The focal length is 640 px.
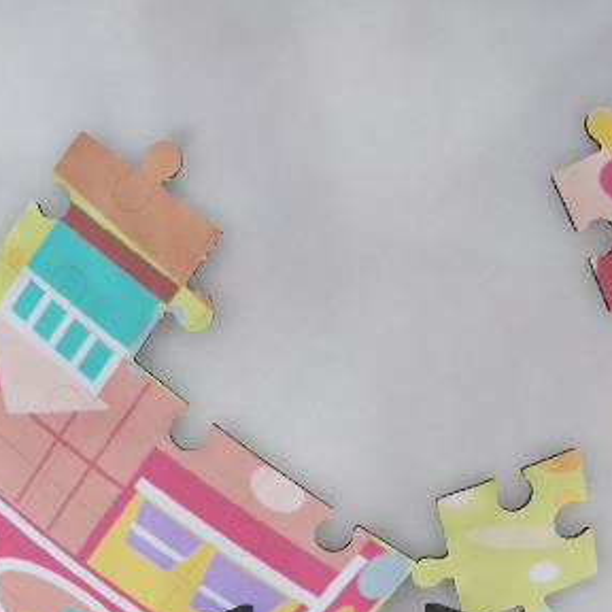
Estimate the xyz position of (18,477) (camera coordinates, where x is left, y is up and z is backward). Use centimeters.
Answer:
(9.1, -5.5, -18.4)

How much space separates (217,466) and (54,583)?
0.072 m

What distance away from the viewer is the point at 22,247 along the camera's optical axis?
182 mm

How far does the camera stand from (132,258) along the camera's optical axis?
181mm

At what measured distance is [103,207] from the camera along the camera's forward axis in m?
0.181

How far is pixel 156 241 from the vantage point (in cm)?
18.1

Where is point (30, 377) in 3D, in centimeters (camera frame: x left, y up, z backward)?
(8.5, -2.3, -18.3)

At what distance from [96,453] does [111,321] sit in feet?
0.133

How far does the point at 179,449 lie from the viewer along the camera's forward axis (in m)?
0.182

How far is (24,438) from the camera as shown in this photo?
0.184 m

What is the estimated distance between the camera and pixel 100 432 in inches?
7.21

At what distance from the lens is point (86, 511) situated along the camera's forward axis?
184 millimetres

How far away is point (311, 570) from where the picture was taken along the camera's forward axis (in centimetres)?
18.2

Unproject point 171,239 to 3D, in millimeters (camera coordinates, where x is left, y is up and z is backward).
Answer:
(39, 19, -181)

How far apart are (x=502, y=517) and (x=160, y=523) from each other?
103mm
